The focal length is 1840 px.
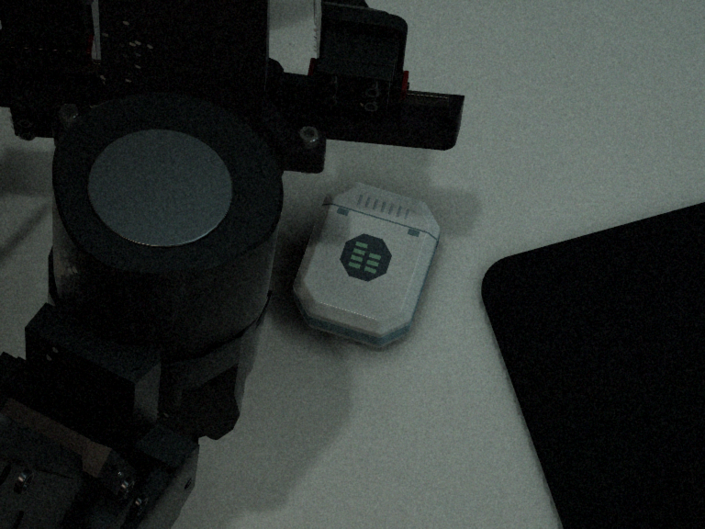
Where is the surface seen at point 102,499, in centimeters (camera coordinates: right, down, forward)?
(-6.6, 6.2, 48.7)

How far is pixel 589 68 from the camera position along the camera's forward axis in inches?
28.36

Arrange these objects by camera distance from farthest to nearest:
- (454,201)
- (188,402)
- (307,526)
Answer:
(454,201), (307,526), (188,402)

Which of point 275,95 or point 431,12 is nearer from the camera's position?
point 275,95

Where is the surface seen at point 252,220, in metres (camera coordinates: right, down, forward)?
(-0.026, -0.011, 0.473)

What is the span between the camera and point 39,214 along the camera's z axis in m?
0.69

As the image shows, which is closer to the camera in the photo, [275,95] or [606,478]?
[275,95]

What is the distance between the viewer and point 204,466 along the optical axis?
0.66 metres

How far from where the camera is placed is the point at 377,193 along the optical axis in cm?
67.4

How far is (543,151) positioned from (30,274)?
0.20 metres

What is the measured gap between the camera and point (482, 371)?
67.1 cm

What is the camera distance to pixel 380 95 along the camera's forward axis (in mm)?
585

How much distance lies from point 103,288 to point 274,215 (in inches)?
1.88

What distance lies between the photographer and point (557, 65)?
721mm

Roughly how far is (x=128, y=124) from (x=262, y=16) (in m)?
0.07

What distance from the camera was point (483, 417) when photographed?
0.66 m

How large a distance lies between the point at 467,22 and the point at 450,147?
13.9 centimetres
